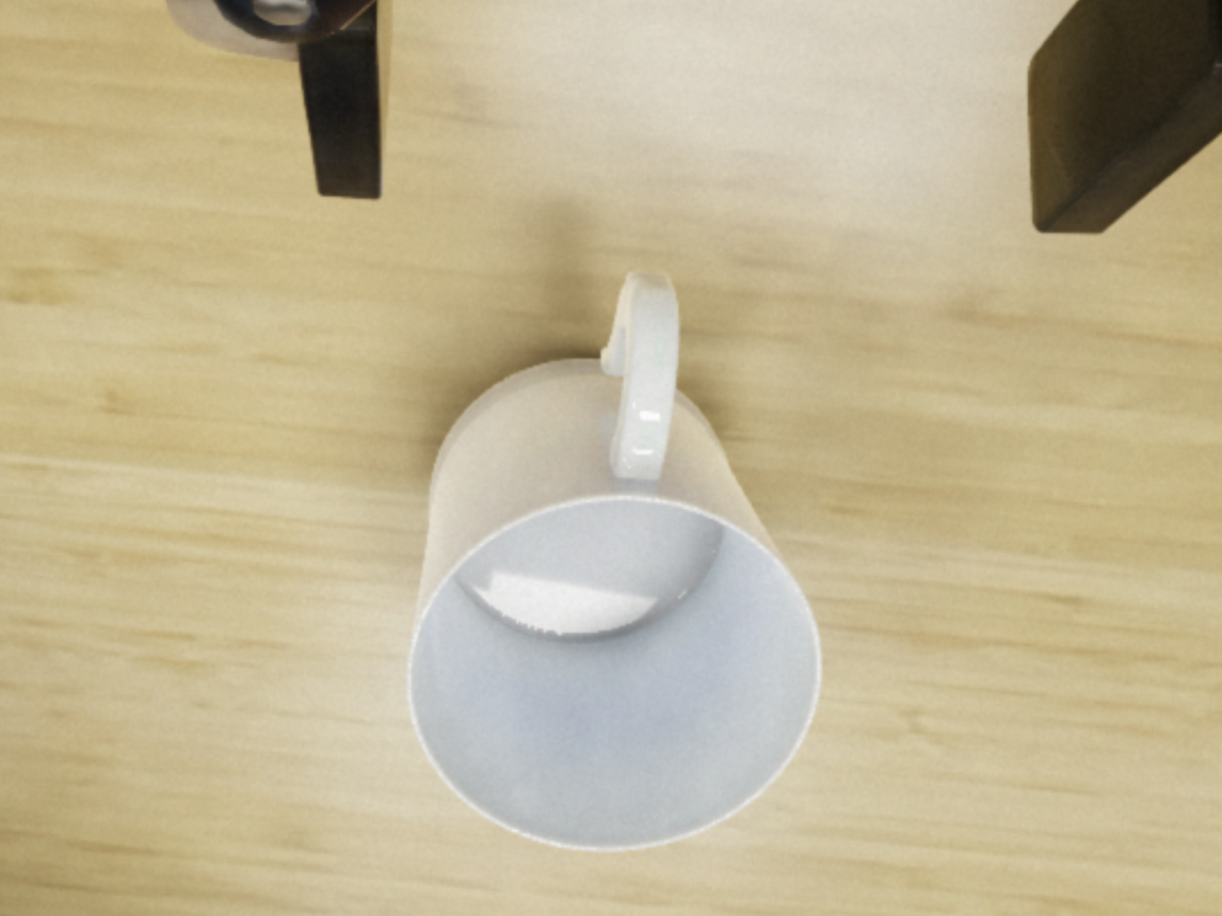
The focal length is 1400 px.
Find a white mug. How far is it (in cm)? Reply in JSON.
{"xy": [574, 556], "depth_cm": 31.3}
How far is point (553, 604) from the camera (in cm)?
31.9
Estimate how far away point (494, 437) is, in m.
0.277
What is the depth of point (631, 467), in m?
0.235
